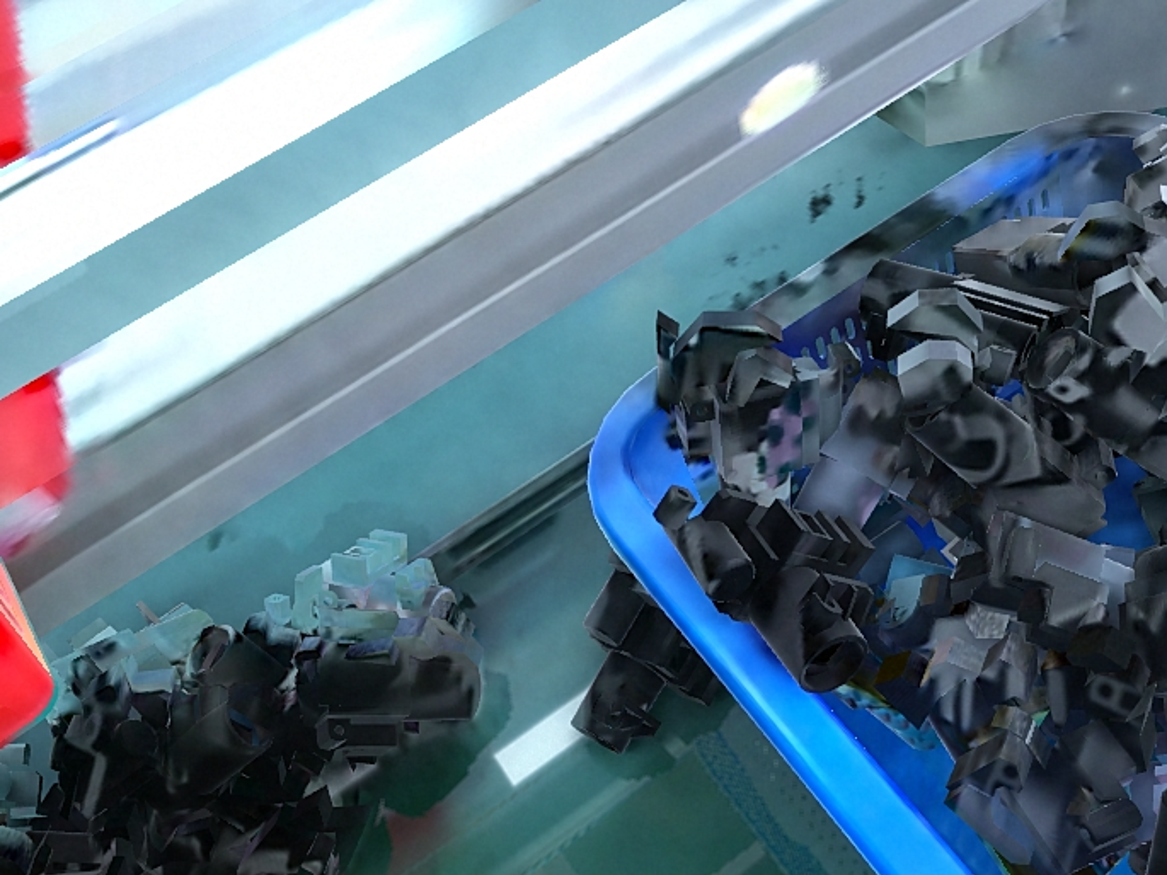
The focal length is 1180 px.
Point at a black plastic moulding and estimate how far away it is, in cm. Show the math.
Location: (801, 606)
Edge pixels: (712, 497), (867, 642)
Size in pixels = √((867 − 712)² + (642 − 497)²) = 212 px
True size ≈ 6.9 cm
Depth = focal length × true size / size in pixels = 1180 × 6.9 / 212 = 38.4 cm
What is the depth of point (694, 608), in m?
0.412
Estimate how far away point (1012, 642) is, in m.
0.390
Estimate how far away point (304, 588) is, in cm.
54.1
